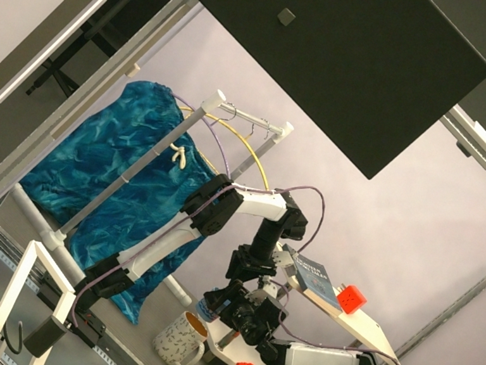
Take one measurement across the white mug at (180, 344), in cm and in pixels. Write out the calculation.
Real span ≈ 14.3 cm
Edges: (163, 361), (203, 325)
Span in pixels = √((203 - 163)² + (361 - 325)²) = 54 px
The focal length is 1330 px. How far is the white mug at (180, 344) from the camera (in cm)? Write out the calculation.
Depth = focal length × real span / span in pixels = 1330 × 14.3 / 54 = 352.2 cm
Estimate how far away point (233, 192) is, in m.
3.096
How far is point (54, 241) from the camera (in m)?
3.300
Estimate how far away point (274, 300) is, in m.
3.232
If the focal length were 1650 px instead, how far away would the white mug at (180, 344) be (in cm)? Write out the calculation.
Depth = focal length × real span / span in pixels = 1650 × 14.3 / 54 = 436.9 cm
